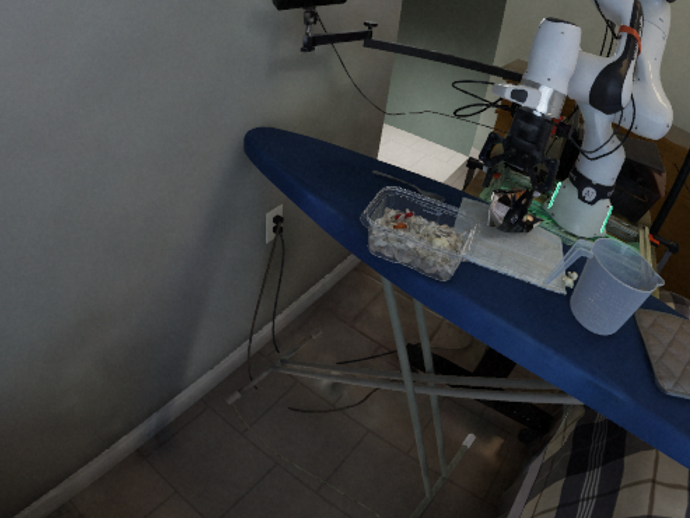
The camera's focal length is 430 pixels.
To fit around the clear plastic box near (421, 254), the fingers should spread 18.3 centimeters.
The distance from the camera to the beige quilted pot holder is 48.5 centimeters.
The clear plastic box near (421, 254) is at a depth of 64.0 centimeters.
